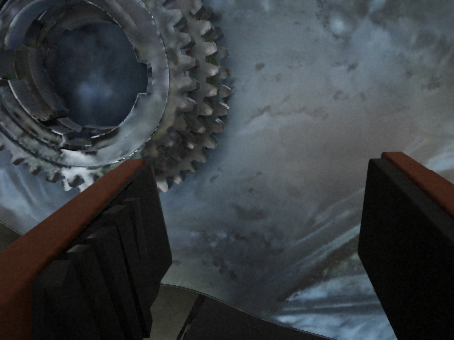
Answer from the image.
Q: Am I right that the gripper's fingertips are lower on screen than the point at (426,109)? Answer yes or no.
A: Yes.
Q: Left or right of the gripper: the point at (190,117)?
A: left
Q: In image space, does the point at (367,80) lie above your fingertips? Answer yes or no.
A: Yes.
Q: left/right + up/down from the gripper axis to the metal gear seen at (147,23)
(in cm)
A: 3.8 left, then 4.1 up
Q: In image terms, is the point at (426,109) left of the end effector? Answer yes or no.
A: No.
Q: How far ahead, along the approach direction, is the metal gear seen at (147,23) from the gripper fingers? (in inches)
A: 1.9
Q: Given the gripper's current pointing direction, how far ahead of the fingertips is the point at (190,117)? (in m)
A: 0.055
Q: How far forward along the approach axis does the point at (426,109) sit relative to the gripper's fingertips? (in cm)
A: 7.5
